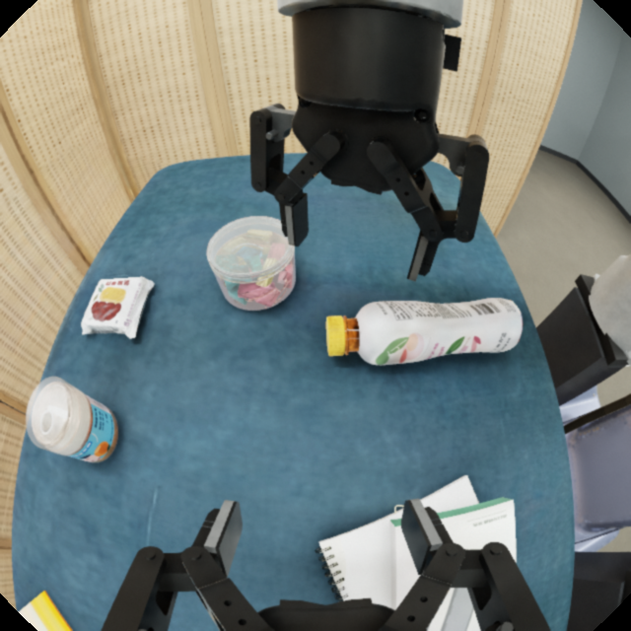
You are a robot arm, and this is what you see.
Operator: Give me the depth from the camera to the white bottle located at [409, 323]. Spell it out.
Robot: twenty-six centimetres
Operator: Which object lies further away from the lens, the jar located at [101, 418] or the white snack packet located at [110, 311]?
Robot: the white snack packet
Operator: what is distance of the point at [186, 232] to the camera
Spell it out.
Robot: forty-three centimetres
